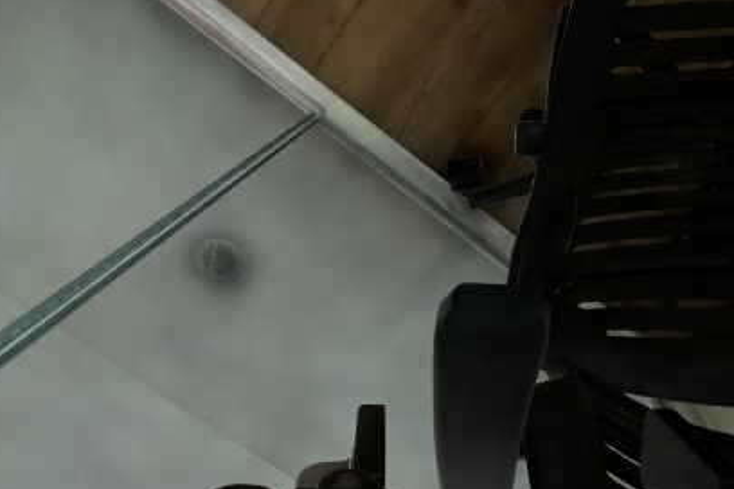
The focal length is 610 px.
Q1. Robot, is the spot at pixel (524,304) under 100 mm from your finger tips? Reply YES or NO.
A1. YES

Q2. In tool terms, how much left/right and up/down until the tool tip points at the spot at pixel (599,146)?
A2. Go 141 mm to the right and 80 mm up.

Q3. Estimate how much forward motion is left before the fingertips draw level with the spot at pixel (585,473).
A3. Approx. 184 mm.

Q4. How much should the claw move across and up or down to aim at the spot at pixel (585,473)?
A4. The offset is 87 mm to the right and 118 mm down.

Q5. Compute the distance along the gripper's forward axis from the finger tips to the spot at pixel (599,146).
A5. Roughly 375 mm.

